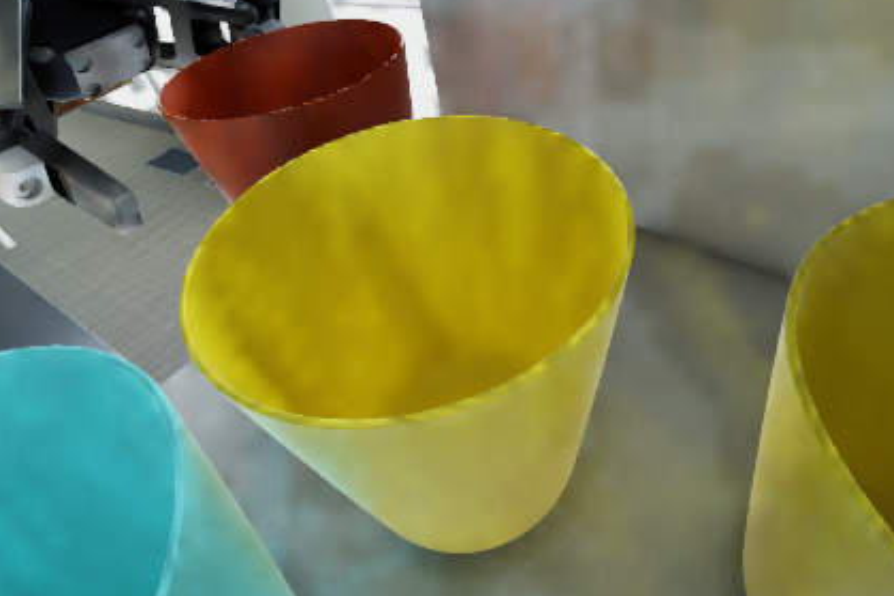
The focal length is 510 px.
[INFO] the yellow cup near (x=472, y=400) est. width: 8.1 centimeters
[INFO] the yellow cup near (x=472, y=400) depth (from camera): 6.1 centimeters
